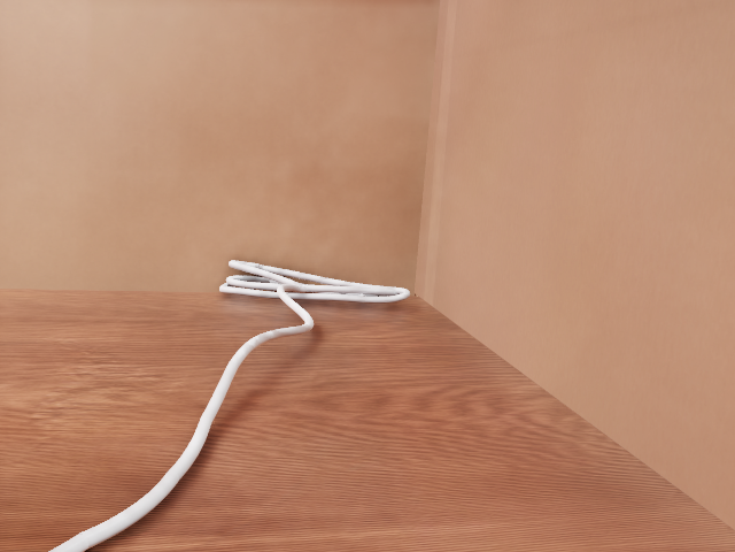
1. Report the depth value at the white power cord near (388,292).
32.3 inches
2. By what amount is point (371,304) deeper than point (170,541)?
19.5 inches
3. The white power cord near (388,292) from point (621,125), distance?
14.9 inches
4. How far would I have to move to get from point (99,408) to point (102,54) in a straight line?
17.1 inches
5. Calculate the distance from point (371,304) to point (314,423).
14.1 inches
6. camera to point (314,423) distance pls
18.8 inches
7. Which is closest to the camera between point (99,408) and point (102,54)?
Point (99,408)
